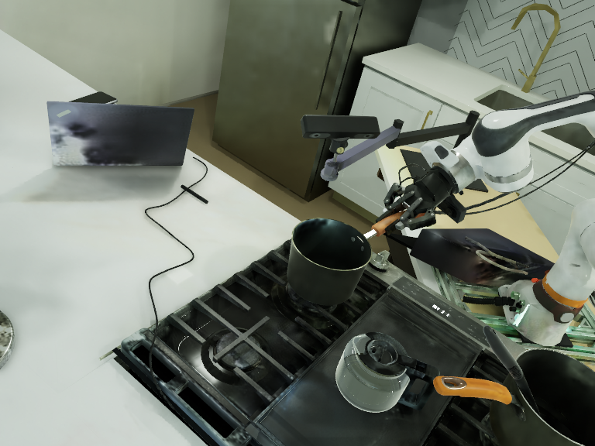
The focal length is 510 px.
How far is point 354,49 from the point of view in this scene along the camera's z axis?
2.523 m

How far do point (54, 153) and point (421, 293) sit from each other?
37.53 inches

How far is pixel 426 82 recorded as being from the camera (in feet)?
7.993

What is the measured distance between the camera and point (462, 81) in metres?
2.571

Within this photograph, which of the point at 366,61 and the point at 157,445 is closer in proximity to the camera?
the point at 157,445

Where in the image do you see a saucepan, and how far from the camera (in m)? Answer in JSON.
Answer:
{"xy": [322, 278], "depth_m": 0.990}

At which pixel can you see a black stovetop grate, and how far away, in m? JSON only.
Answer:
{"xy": [201, 307], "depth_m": 0.978}

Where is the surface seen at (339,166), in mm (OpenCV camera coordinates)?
(97, -131, 1164)

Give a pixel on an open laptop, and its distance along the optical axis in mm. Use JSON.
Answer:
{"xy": [160, 128], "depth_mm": 1255}

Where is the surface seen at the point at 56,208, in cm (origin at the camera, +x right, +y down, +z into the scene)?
(-55.0, -3.3, 115.2)

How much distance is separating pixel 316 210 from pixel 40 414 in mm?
2311

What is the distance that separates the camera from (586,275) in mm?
1268

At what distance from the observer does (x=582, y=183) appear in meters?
2.141

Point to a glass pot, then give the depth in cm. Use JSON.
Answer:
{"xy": [378, 364], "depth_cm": 83.7}

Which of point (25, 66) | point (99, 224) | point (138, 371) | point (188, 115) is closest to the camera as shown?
point (138, 371)

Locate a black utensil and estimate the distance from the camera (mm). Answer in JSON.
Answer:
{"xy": [493, 339], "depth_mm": 747}

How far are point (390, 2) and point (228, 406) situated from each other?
2323 millimetres

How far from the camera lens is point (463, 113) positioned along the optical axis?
2361 millimetres

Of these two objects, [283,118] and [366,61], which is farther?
[283,118]

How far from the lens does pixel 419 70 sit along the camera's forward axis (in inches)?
100.69

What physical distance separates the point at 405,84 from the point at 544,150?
28.13 inches

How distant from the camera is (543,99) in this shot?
8.626 feet
